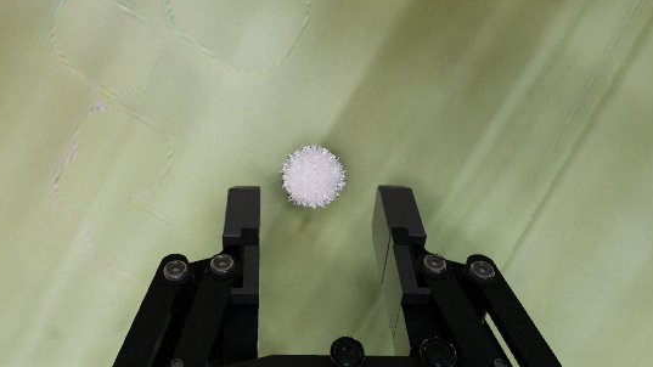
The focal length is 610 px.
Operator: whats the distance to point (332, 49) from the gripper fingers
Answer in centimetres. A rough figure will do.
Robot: 5 cm
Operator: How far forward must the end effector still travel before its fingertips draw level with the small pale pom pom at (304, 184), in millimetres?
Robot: 13 mm
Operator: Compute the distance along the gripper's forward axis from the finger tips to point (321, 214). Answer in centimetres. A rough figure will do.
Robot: 2 cm
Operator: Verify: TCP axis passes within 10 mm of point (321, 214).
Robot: no
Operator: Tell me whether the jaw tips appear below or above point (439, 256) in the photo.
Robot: above
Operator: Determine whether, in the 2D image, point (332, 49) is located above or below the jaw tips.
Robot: above
